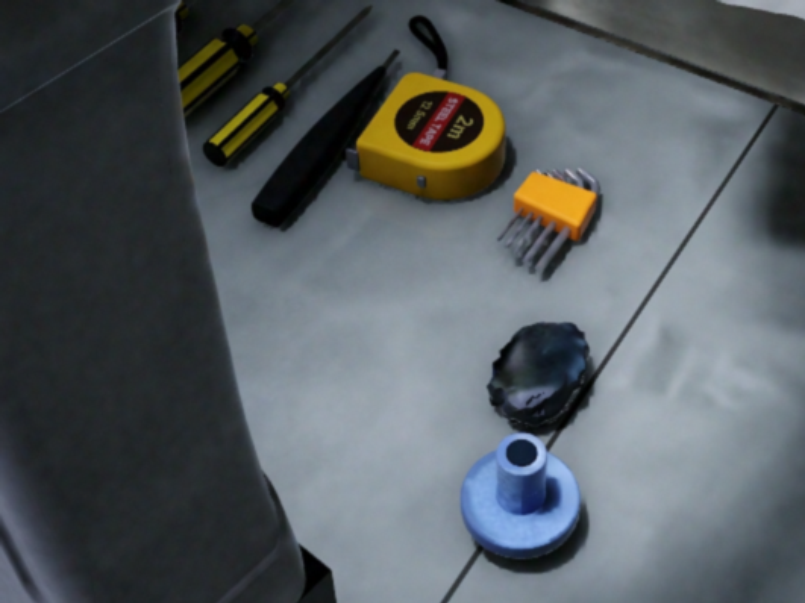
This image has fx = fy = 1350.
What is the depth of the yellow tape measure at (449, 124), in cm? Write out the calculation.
Actual span ≈ 6.0 cm
Opposite edges: (389, 95), (504, 151)
Span in the image = √((504 − 389)² + (151 − 95)²) = 128 px
Depth = focal length × actual span / span in the image = 1350 × 6.0 / 128 = 63.3 cm
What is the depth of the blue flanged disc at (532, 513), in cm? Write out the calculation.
Actual span ≈ 4.4 cm
Opposite edges: (479, 460), (562, 543)
Span in the image = √((562 − 479)² + (543 − 460)²) = 117 px
Depth = focal length × actual span / span in the image = 1350 × 4.4 / 117 = 50.8 cm
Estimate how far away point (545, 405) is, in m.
0.520
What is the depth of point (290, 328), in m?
0.563
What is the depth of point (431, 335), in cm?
56.0
